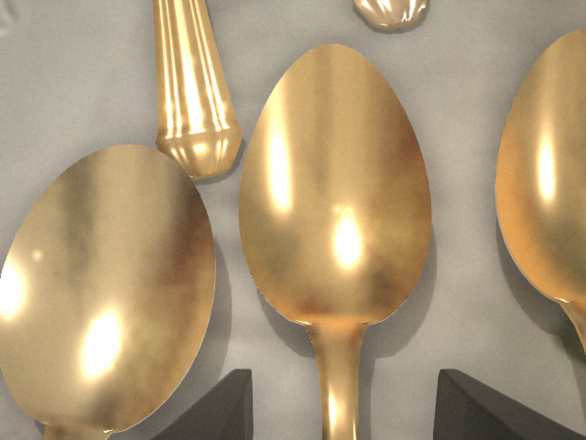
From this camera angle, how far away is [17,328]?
12.0 cm

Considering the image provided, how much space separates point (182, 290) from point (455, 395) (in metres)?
0.052

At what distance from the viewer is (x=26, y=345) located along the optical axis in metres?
0.119

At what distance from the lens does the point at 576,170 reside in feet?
0.438

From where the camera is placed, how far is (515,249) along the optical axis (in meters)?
0.122

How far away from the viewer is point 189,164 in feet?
0.444

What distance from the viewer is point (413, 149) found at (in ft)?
0.419

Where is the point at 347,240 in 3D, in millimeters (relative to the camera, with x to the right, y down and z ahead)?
(10, 4, 130)

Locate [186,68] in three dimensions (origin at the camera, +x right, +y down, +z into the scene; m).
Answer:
(-0.022, -0.031, 0.140)

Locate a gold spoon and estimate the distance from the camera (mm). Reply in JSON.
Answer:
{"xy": [339, 139], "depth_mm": 134}

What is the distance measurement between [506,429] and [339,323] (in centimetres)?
4.6

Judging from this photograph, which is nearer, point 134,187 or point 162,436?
point 162,436

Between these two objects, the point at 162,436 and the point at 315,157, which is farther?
the point at 315,157

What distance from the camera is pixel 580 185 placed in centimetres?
13.3

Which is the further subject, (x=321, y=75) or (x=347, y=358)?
(x=321, y=75)

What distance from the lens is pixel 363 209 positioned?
0.131m

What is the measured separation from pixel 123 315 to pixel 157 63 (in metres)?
0.052
